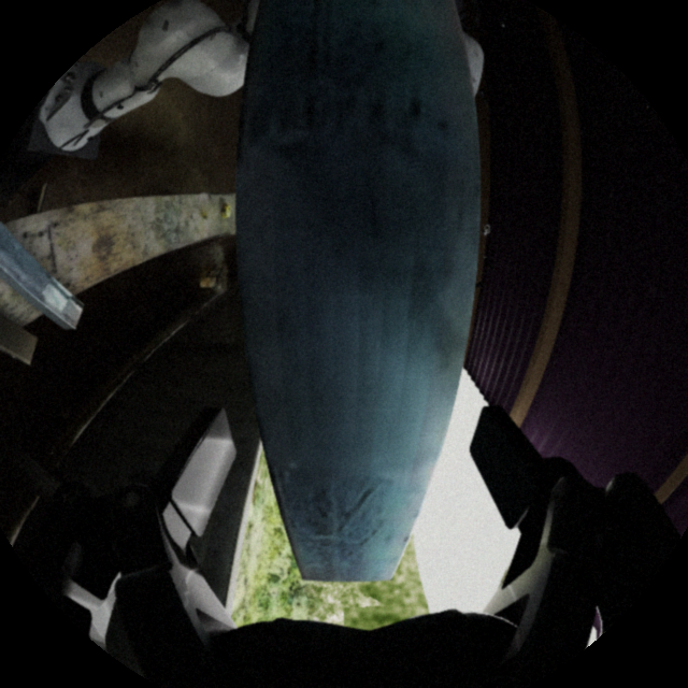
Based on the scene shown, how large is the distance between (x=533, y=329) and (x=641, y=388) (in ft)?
2.774

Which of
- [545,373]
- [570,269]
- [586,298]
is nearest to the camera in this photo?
[586,298]

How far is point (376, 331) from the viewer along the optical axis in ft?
0.268

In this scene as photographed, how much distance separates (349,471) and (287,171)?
0.112 meters

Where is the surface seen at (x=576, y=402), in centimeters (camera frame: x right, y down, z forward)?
(119.3, 30.0, 98.7)

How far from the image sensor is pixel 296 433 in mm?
97

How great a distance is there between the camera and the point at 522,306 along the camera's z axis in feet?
4.939

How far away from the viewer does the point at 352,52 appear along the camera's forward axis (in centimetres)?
4.8

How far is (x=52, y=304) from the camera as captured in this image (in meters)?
0.264

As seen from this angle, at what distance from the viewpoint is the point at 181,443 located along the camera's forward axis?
0.199 feet

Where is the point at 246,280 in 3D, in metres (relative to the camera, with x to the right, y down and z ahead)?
(-0.029, -0.019, 0.076)

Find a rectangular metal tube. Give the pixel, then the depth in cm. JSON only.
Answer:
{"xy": [397, 98], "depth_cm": 5.5}

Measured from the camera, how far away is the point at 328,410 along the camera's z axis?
92 millimetres

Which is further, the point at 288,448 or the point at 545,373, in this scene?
the point at 545,373

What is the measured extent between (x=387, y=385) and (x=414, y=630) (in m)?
0.072

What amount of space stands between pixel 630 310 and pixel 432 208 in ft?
4.303

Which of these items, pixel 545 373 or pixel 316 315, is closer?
pixel 316 315

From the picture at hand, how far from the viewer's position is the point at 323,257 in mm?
74
